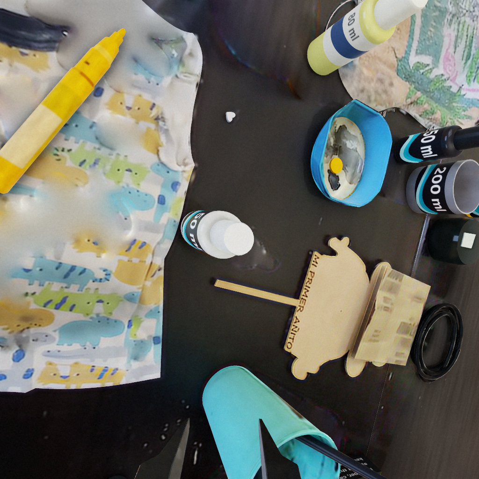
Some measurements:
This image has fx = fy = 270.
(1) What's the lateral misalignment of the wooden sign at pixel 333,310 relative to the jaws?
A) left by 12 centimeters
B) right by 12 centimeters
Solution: B
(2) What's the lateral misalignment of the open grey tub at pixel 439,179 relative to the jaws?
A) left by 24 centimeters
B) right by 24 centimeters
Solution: B
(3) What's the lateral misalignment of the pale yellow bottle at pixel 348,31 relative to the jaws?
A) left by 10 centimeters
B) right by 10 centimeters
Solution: B
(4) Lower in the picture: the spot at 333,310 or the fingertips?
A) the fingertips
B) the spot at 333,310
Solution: A
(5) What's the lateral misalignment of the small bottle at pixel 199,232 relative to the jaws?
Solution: left by 2 centimeters
